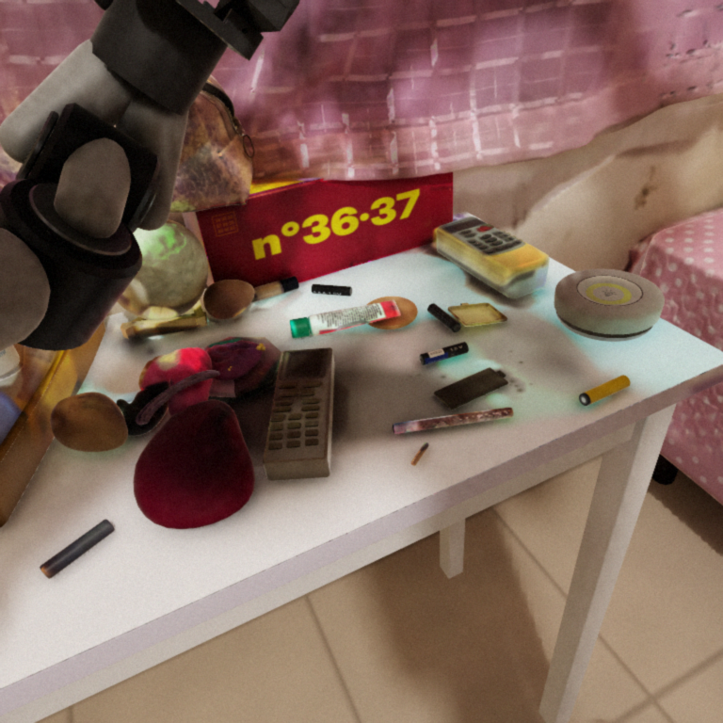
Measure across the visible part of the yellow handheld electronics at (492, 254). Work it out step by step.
Actual size ≈ 6.1 cm
Edges: (478, 278), (506, 232)
Size in the image = √((506 − 478)² + (278 − 232)²) = 54 px
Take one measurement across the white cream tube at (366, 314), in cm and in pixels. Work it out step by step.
Actual size ≈ 8.8 cm
Edges: (309, 326), (398, 308)
Size in the image = √((398 − 309)² + (326 − 308)²) = 91 px
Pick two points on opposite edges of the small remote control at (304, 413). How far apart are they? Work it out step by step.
Actual size ≈ 4.7 cm
Edges: (271, 412), (332, 415)
Size in the image = √((332 − 271)² + (415 − 412)²) = 61 px
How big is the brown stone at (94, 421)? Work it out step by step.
Actual size ≈ 5.2 cm
Edges: (53, 433), (122, 414)
Size in the image = √((122 − 53)² + (433 − 414)²) = 72 px
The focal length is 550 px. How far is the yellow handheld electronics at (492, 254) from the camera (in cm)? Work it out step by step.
Depth = focal length × actual size ÷ size in the image = 550 × 6.1 ÷ 54 = 62.1 cm
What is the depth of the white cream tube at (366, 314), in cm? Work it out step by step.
Depth = focal length × actual size ÷ size in the image = 550 × 8.8 ÷ 91 = 53.2 cm
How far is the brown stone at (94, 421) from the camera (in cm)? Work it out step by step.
Depth = focal length × actual size ÷ size in the image = 550 × 5.2 ÷ 72 = 39.7 cm
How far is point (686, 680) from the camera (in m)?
0.939
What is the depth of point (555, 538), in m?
1.177
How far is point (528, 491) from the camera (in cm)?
128.2
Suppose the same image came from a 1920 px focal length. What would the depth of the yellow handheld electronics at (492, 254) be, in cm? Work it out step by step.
Depth = focal length × actual size ÷ size in the image = 1920 × 6.1 ÷ 54 = 216.9 cm
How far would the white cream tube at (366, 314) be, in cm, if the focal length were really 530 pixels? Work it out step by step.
Depth = focal length × actual size ÷ size in the image = 530 × 8.8 ÷ 91 = 51.3 cm
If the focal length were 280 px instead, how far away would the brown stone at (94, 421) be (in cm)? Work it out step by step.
Depth = focal length × actual size ÷ size in the image = 280 × 5.2 ÷ 72 = 20.2 cm
